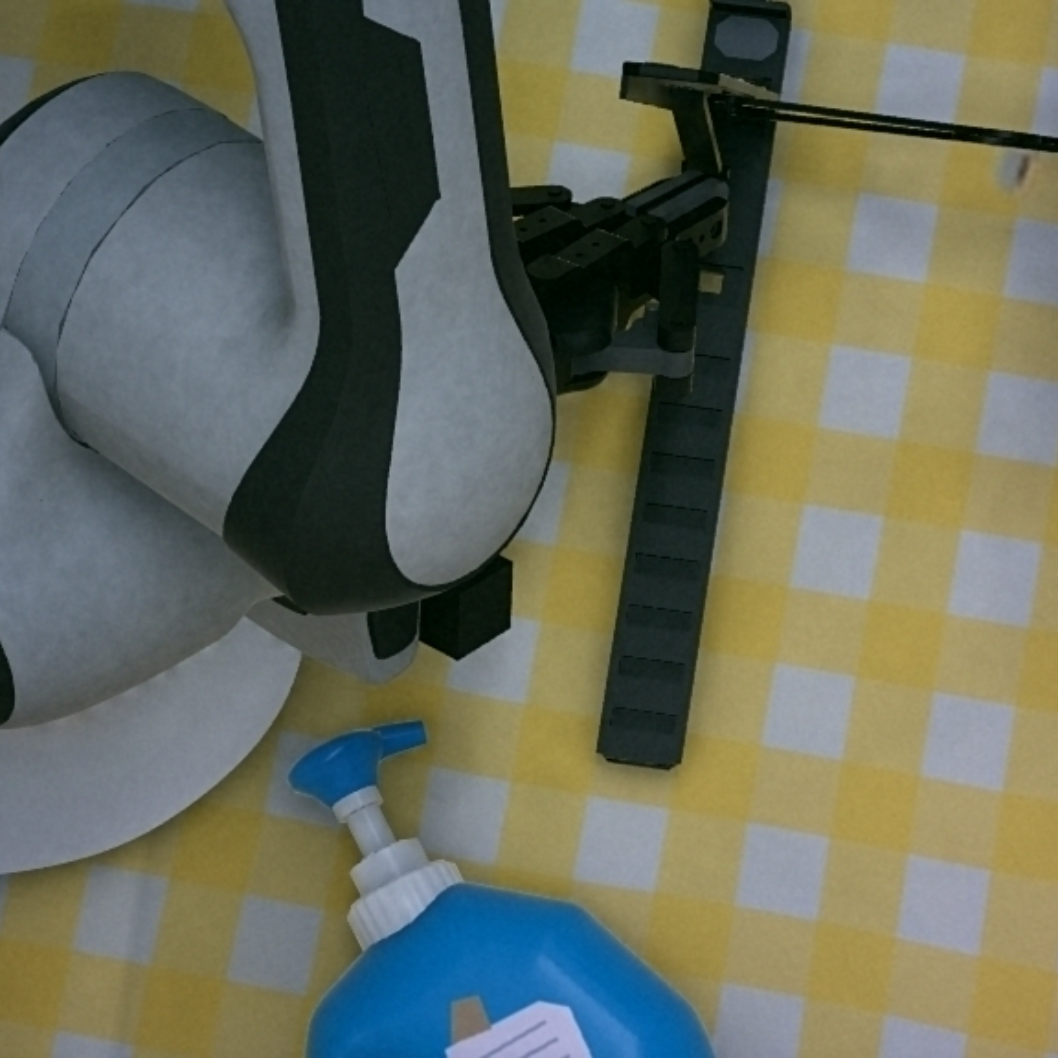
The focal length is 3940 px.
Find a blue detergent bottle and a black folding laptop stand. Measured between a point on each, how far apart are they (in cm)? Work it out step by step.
Blue detergent bottle: pixel (329, 772), depth ~ 128.7 cm
Black folding laptop stand: pixel (636, 733), depth ~ 132.1 cm
Offset across the image ~ 10.1 cm
Depth offset = 132.1 - 128.7 = 3.4 cm
Straight-line distance = sqrt(offset across the image**2 + depth offset**2) = sqrt(10.1**2 + 3.4**2) = 10.7 cm
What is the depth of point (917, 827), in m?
1.317
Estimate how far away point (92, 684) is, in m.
1.093
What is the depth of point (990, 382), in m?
1.345
